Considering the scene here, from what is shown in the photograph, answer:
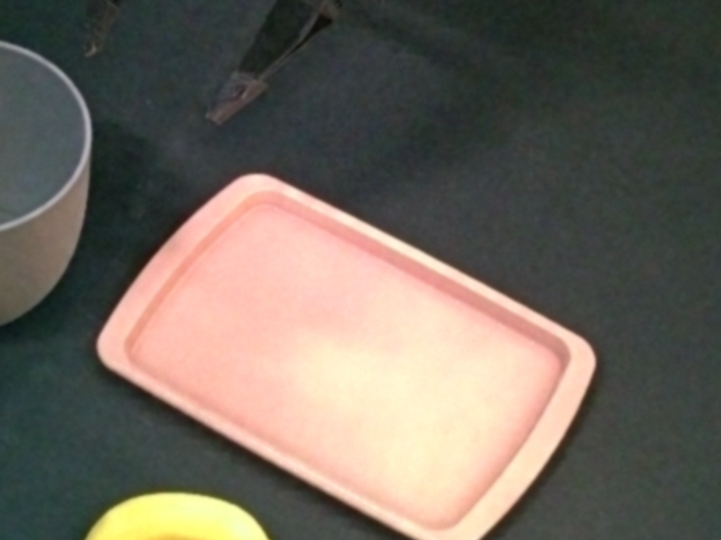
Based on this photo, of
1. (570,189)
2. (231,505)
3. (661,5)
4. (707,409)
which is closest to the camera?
(231,505)

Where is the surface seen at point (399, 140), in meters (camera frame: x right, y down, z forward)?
(0.021, -0.069, 1.339)

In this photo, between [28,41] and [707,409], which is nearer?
[707,409]

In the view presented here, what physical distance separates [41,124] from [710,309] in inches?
13.92

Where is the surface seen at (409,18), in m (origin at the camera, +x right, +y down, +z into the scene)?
(0.027, -0.141, 1.394)

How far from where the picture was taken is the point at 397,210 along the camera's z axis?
1309mm

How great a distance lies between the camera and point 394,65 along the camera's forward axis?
54.00 inches

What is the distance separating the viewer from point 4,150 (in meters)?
1.266

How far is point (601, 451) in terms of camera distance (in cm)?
122.5

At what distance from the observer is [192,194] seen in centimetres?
130.7

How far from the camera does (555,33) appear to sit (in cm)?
139.5

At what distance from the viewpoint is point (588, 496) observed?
1.209 metres

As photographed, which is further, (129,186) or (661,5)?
(661,5)

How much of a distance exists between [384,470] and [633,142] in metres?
0.258

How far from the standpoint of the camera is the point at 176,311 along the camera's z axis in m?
1.256

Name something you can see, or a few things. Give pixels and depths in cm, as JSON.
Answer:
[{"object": "pink tray", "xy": [321, 373], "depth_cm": 123.9}, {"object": "yellow banana", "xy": [199, 535], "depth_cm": 114.9}]

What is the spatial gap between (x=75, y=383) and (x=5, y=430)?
0.142 feet

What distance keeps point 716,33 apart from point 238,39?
0.269 m
